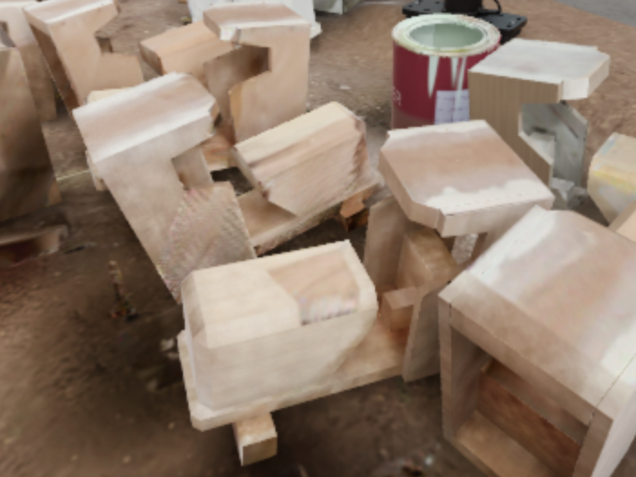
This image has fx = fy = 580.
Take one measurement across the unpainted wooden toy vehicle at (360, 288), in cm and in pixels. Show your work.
Actual size ≈ 28.1 cm
Edge pixels: (190, 411), (529, 168)
Size in the image = √((529 − 190)² + (411 − 168)²) = 417 px
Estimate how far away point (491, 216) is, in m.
0.361
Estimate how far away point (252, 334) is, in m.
0.359
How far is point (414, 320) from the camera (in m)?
0.401
